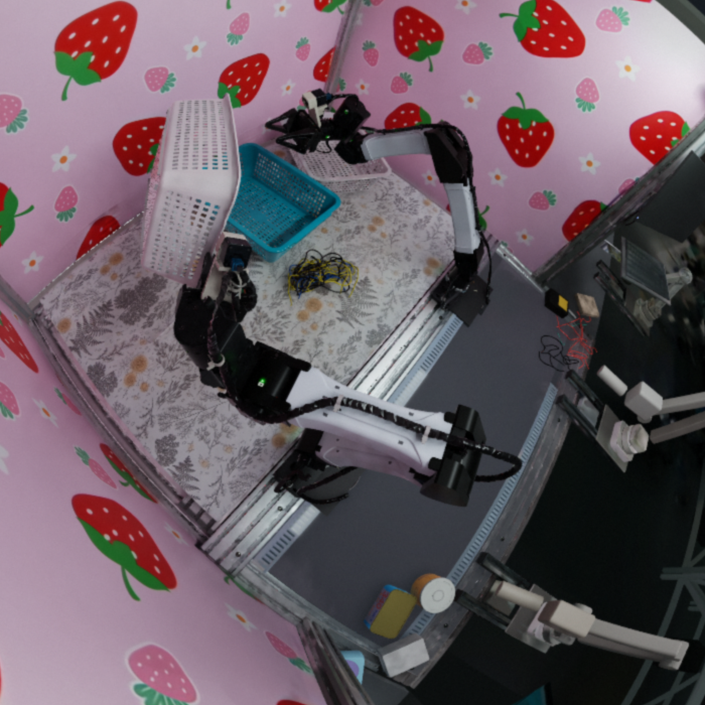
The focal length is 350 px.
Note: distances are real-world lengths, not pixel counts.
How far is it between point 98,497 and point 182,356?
0.390 metres

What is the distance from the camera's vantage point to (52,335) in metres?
0.669

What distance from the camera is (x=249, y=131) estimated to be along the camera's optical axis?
0.937 m

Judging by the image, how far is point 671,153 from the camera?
1.696 ft

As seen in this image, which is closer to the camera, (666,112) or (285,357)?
(285,357)

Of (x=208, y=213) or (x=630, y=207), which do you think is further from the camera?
(x=630, y=207)

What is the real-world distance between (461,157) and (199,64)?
663mm

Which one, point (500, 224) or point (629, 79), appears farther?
point (500, 224)

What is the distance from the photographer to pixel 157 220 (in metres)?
0.426

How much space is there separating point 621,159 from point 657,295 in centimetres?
36.9

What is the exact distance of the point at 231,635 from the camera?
32.6cm

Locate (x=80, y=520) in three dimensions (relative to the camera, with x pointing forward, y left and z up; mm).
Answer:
(274, 294, -186)

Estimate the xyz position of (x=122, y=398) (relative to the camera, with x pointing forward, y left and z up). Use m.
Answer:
(0.636, 0.486, -0.100)

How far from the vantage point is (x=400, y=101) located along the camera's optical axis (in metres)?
0.941

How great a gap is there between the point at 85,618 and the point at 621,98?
4.100 feet

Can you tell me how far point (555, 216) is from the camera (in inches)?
35.79

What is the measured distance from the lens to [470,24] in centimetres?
61.9
